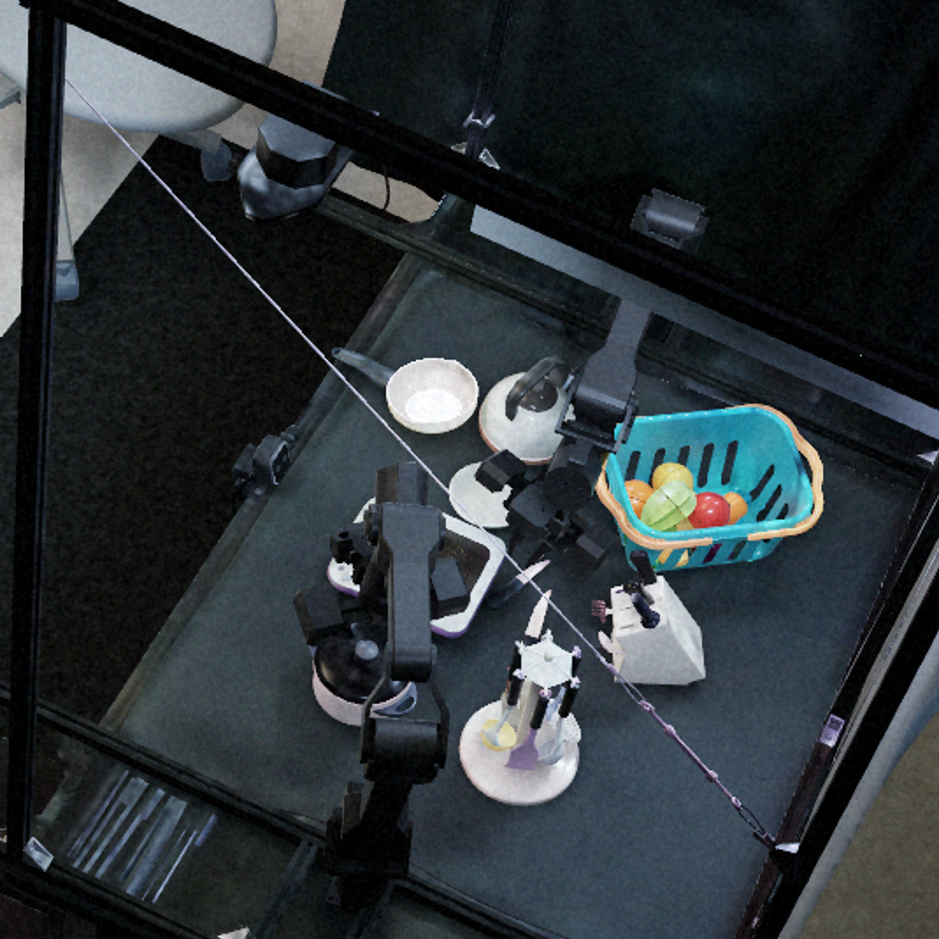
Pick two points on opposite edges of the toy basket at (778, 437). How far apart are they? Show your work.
Physical size ≈ 19.1 cm
Edge pixels: (701, 410), (719, 565)
Size in pixels = √((719 - 701)² + (565 - 410)²) = 156 px
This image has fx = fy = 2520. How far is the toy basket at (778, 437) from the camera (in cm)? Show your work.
Depth = focal length · physical size / size in pixels = 2520 · 19.1 / 156 = 308.5 cm
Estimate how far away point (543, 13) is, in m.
3.201
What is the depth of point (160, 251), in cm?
422.5
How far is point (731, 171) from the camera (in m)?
3.340
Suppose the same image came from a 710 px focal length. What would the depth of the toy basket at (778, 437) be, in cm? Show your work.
Depth = focal length · physical size / size in pixels = 710 · 19.1 / 156 = 86.9 cm
